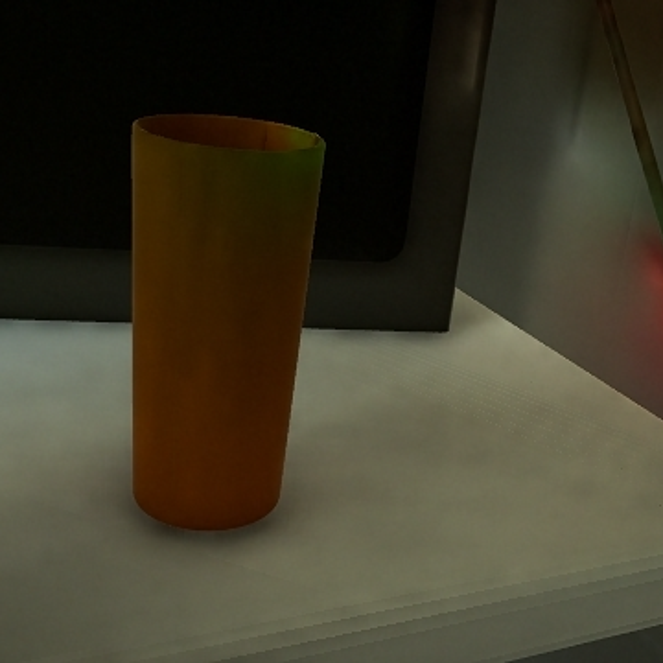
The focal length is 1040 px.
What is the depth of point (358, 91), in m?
0.466
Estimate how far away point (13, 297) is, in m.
0.472
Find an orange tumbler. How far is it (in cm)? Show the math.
Pixel: (249, 299)
Edges: (229, 116), (229, 529)
Apparent size = 529 - 116 = 413 px
Actual size ~ 13.0 cm
Depth = focal length * actual size / apparent size = 1040 * 13.0 / 413 = 32.7 cm
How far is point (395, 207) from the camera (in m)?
0.493
